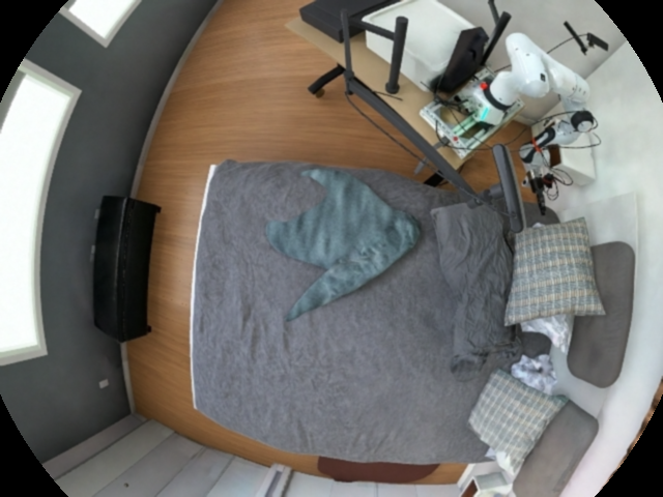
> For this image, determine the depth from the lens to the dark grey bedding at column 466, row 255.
953 mm
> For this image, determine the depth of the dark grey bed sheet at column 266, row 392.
1146 mm
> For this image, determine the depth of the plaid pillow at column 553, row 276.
755 mm
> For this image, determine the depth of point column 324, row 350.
1091 mm
